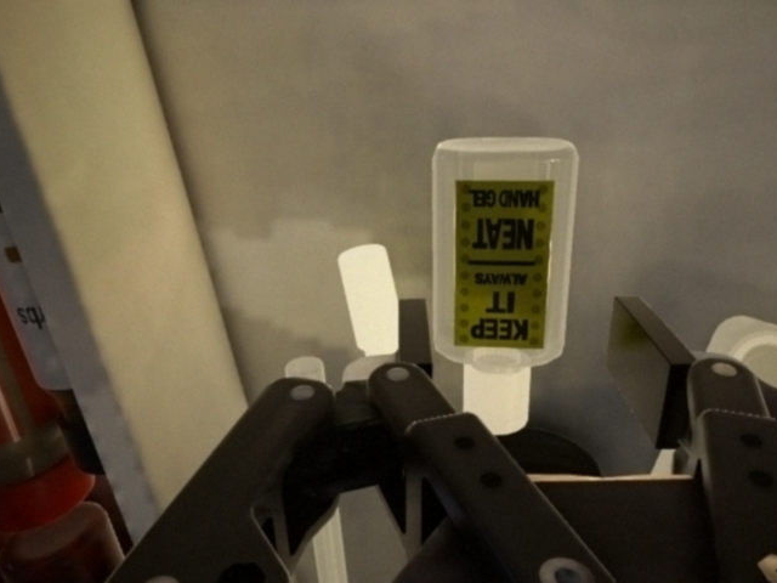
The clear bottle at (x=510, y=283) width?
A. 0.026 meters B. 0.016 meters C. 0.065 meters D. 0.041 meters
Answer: D.
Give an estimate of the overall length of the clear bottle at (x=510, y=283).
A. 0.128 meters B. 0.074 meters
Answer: B.
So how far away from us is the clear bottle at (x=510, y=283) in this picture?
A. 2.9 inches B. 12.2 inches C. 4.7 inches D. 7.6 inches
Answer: D.
